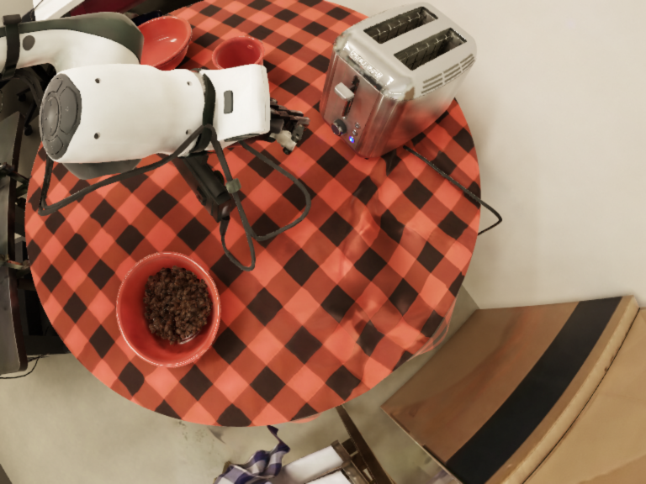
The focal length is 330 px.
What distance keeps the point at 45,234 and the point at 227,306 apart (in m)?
0.40

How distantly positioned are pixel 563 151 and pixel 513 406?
0.55m

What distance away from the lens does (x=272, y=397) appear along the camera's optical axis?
454mm

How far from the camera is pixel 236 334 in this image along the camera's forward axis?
47.2 cm

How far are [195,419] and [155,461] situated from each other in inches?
38.40

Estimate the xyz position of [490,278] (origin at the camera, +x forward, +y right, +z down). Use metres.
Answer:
(1.068, 0.588, 0.128)

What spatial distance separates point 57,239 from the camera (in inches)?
18.95

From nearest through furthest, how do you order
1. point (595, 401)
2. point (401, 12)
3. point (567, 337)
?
point (401, 12), point (595, 401), point (567, 337)

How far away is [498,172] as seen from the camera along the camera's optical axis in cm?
75.3

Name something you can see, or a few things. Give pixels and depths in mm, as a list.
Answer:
- chair (374, 465): 632 mm
- silver toaster (369, 71): 390 mm
- red bowl (151, 353): 419 mm

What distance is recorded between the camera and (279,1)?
64.1cm

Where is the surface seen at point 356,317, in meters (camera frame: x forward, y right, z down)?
(0.490, 0.050, 0.113)

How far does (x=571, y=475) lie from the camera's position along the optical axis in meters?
0.35

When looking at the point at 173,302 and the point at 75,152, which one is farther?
the point at 173,302

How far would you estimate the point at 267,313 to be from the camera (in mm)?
483

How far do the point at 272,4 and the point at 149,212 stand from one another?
548 millimetres

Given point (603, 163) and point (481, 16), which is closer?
point (603, 163)

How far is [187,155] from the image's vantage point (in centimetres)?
29.8
